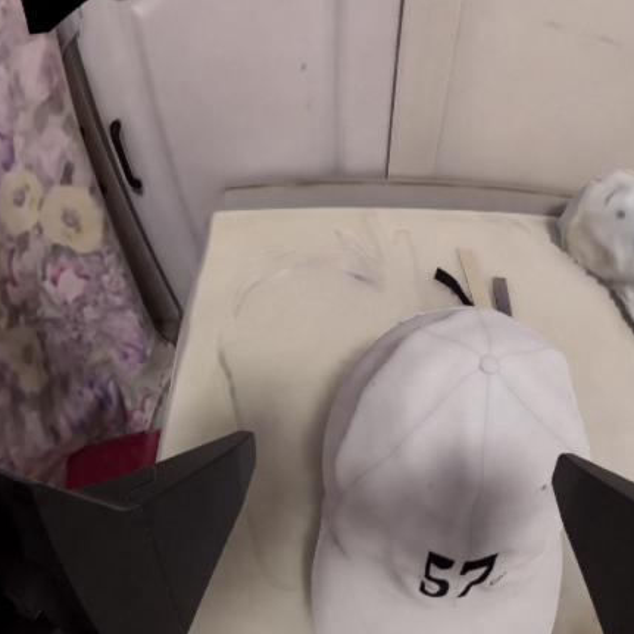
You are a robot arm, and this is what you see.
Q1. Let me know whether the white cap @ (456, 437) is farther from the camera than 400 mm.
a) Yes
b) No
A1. b

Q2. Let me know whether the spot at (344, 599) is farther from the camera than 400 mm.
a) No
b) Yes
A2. a

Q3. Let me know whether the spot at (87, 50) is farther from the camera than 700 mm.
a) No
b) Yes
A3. a

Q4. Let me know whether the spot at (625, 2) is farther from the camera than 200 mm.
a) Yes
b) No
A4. a

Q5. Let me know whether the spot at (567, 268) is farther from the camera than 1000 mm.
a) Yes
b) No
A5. b

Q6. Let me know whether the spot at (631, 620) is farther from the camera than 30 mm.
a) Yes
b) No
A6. a

